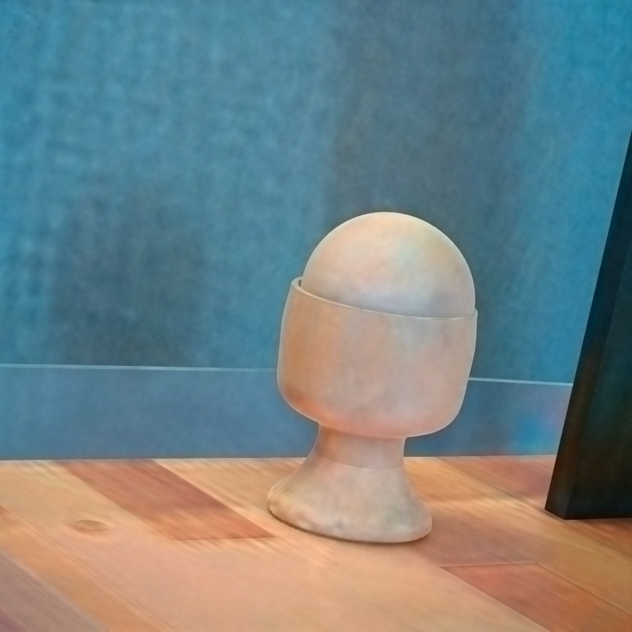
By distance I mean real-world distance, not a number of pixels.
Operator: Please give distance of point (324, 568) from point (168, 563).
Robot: Straight line: 38 millimeters.
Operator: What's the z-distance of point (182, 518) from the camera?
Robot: 564 millimeters from the camera.
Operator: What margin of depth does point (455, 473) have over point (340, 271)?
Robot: Roughly 88 millimeters farther from the camera.
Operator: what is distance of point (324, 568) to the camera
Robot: 541 millimeters from the camera.
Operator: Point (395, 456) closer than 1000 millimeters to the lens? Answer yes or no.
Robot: Yes
